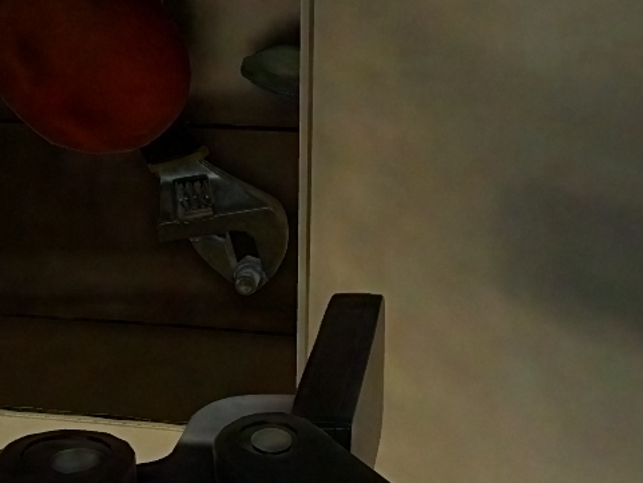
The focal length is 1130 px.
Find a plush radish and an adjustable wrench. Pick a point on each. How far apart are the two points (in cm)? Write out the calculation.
Plush radish: pixel (114, 32), depth ≈ 40.6 cm
Adjustable wrench: pixel (207, 237), depth ≈ 50.1 cm
Difference across the image ≈ 7.1 cm
Depth difference = 50.1 − 40.6 = 9.5 cm
Straight-line distance = √(difference across the image² + depth difference²) = √(7.1² + 9.5²) = 11.9 cm
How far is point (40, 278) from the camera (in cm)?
53.5
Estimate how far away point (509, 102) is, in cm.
17.5
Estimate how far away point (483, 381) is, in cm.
19.6
